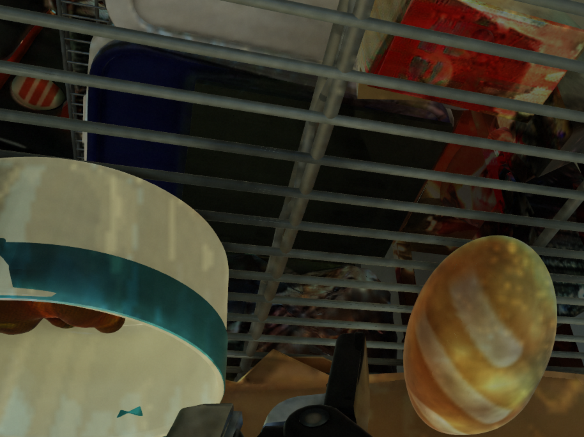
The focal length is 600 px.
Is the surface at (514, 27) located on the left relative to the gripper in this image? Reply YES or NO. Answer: NO.
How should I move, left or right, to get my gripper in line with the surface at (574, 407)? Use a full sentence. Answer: The surface at (574, 407) lies to the gripper's right.
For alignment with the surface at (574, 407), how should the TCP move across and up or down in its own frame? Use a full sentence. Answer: To center the surface at (574, 407) on the tool axis, the gripper moves 7.5 cm right and 12.5 cm down.
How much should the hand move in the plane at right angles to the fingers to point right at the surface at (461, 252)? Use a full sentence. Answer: The lateral and vertical move bringing the gripper in line with the surface at (461, 252) is 0.7 cm left and 0.5 cm up.
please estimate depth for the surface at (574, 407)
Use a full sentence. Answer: The surface at (574, 407) has a depth from the camera of 35.9 cm.
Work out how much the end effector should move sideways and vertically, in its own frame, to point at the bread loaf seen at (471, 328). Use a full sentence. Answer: The in-plane displacement from the gripper axis to the bread loaf seen at (471, 328) amounts to 0.5 cm left and 1.8 cm down.
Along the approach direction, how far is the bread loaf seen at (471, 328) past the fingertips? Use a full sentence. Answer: Along the tool axis, the bread loaf seen at (471, 328) sits beyond the tool tip by 4.9 cm.
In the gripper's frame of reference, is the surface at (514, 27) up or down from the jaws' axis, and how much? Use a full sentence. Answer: The up/down move of the end effector in its own frame that lines it up with the surface at (514, 27) is 10.5 cm up.
